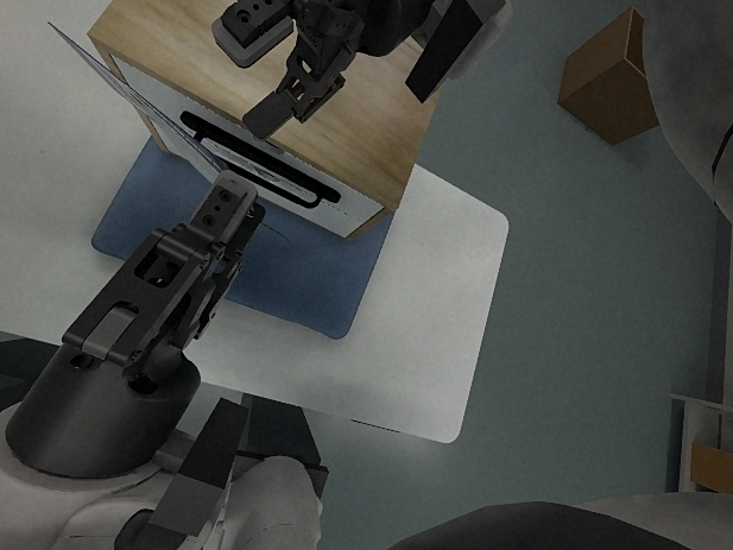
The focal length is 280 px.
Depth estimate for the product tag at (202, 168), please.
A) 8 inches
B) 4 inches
A

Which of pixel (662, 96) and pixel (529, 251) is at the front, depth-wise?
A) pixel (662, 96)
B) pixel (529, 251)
A

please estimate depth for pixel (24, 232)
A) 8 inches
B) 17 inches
B

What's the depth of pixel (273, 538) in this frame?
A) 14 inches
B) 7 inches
A

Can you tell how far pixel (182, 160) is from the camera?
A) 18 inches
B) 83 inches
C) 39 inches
A

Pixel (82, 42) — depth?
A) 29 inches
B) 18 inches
B

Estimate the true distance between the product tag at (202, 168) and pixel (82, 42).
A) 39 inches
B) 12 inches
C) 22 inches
C

